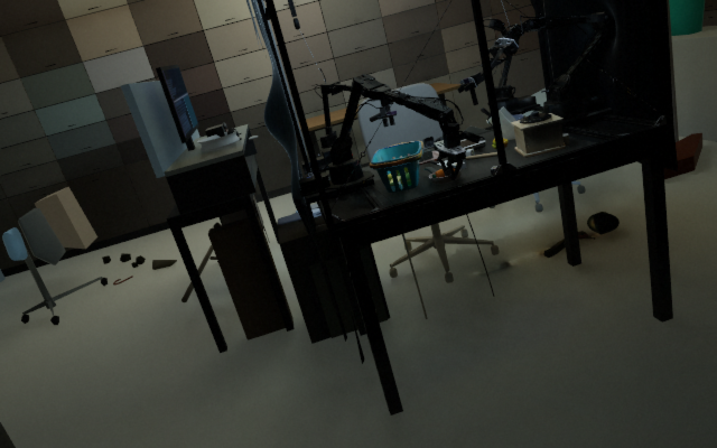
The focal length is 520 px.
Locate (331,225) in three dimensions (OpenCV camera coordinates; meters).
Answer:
(-0.088, 0.005, 1.658)

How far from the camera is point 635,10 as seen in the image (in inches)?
69.54

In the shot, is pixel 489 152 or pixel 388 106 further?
pixel 388 106

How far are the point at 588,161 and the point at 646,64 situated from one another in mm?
398

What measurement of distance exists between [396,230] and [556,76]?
1232 mm

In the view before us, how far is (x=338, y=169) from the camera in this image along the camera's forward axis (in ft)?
6.571

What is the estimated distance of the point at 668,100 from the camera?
1.756m

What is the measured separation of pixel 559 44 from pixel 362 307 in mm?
1471

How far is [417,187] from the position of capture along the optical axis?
1.877 meters

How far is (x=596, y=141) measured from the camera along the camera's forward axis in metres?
1.852

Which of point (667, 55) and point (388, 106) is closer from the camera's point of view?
point (667, 55)

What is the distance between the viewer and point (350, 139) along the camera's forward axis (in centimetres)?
201.5

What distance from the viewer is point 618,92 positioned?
6.518ft

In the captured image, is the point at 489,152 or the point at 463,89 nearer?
the point at 489,152

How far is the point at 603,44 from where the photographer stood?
2.125 metres

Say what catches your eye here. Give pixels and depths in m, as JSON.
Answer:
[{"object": "toy basket", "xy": [393, 165], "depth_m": 1.789}, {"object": "wooden box", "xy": [548, 129], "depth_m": 1.848}]

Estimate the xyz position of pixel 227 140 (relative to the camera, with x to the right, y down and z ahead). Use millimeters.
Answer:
(-659, -422, 2614)

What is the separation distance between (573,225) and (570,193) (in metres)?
0.167
